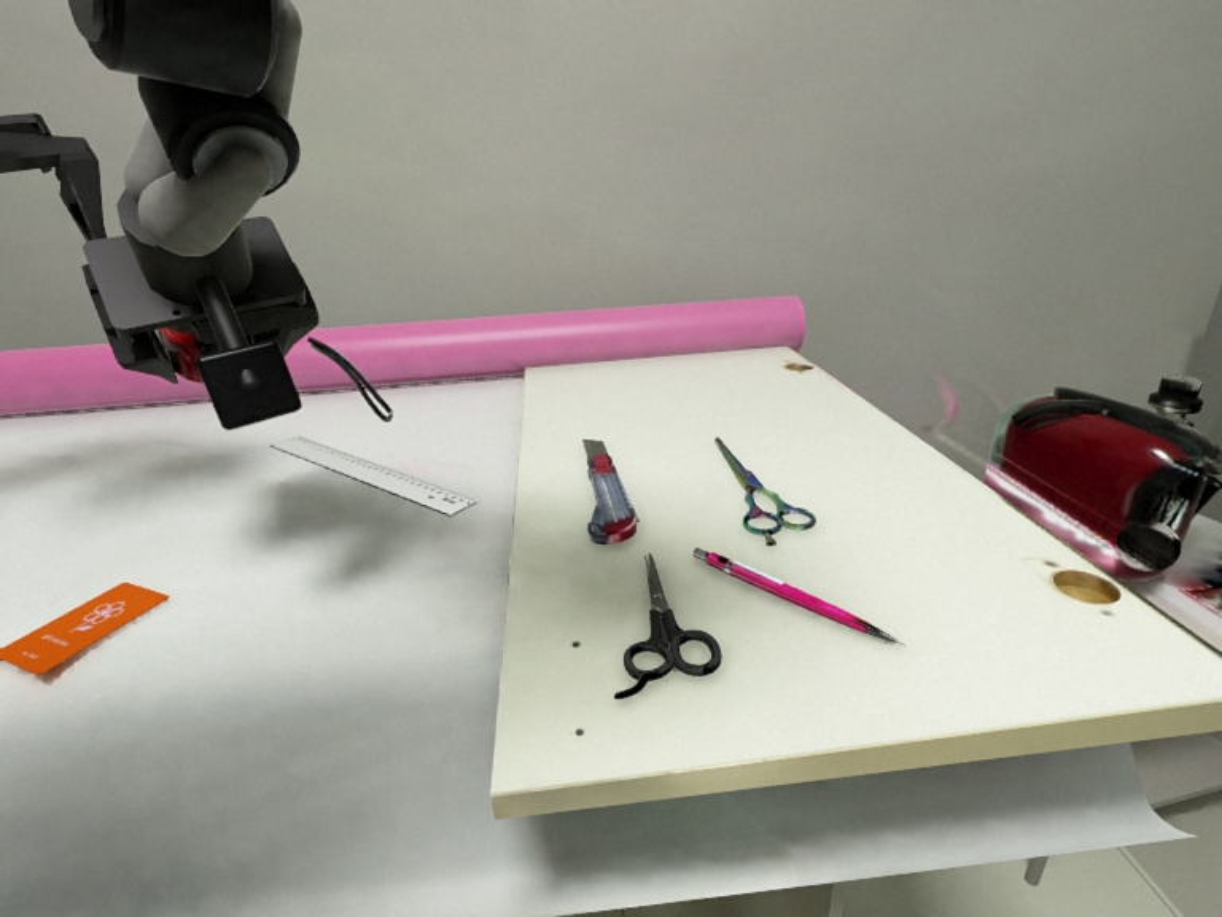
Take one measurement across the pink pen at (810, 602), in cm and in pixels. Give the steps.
Physical size ≈ 14.4 cm
Edge pixels: (693, 550), (905, 644)
Size in pixels = √((905 − 693)² + (644 − 550)²) = 232 px
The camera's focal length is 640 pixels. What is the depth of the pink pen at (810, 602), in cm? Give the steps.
Depth = focal length × physical size ÷ size in pixels = 640 × 14.4 ÷ 232 = 39.7 cm
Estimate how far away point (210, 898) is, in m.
0.38
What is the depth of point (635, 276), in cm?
120.2
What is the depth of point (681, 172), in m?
1.14
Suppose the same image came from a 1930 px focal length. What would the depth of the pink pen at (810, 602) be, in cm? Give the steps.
Depth = focal length × physical size ÷ size in pixels = 1930 × 14.4 ÷ 232 = 119.8 cm
